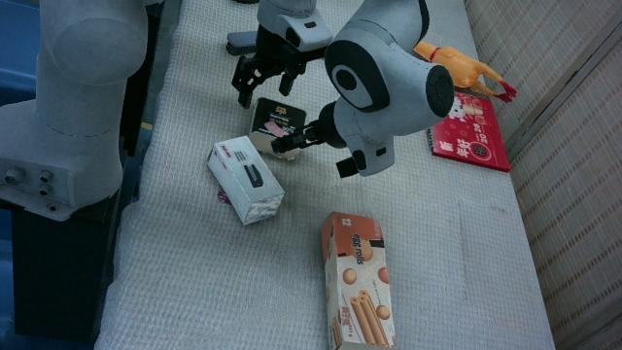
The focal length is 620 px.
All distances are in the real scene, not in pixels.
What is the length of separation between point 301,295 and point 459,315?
27.3cm

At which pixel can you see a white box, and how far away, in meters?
(259, 189), 0.979 meters

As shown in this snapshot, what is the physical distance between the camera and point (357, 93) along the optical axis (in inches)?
32.74

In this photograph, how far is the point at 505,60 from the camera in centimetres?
158.3

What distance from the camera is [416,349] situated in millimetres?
961

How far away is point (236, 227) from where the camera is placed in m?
0.993

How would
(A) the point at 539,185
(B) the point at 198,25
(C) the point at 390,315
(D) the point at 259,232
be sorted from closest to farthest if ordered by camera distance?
(C) the point at 390,315 < (D) the point at 259,232 < (B) the point at 198,25 < (A) the point at 539,185

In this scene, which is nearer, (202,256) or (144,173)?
(202,256)

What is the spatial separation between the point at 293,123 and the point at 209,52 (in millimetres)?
256

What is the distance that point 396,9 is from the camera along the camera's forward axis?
843 millimetres

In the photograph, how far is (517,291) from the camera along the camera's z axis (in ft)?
3.630

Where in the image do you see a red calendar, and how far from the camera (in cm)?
[462,128], 133.0 cm

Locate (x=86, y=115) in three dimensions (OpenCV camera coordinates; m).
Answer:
(-0.283, -0.076, 0.790)

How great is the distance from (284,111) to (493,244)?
45.8cm

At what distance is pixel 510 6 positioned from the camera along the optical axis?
62.05 inches

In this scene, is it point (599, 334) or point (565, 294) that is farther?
point (565, 294)

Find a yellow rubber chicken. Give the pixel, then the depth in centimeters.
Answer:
[459,69], 139.3 centimeters

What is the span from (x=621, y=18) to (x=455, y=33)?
42.6 centimetres

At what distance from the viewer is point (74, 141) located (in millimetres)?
824

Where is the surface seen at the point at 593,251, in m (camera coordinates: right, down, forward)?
(0.575, 0.155, 1.272)
